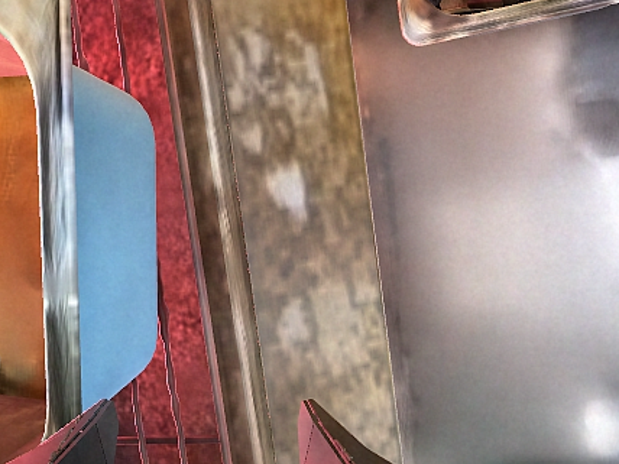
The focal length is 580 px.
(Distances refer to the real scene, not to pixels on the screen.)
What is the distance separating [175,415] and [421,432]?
277 mm

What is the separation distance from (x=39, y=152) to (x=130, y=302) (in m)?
0.08

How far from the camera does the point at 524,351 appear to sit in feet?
1.52

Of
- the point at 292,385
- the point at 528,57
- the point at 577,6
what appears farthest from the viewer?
the point at 528,57

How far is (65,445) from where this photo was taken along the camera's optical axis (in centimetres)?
9.9

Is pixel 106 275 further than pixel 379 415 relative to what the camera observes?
No

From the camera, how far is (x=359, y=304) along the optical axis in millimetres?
299

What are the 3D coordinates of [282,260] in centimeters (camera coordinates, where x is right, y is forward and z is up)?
(-1.4, 28.9, -1.5)

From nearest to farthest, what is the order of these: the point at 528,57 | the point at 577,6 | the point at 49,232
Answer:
the point at 49,232
the point at 577,6
the point at 528,57

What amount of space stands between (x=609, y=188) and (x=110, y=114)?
1.227 feet

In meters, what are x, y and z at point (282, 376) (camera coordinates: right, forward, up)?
(-0.014, 0.289, -0.073)

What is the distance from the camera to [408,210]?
47.3 centimetres

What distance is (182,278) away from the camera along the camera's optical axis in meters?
0.49

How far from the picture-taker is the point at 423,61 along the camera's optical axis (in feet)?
1.52

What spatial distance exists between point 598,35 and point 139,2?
351mm

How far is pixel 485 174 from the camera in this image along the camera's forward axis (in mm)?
461

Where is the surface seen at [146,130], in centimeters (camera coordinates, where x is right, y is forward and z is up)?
(-7.0, 24.2, 4.3)

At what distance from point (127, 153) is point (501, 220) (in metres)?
0.32

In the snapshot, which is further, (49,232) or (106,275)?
(106,275)

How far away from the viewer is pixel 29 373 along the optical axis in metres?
0.24

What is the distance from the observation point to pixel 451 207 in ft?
1.53

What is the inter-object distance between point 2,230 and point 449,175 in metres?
0.33
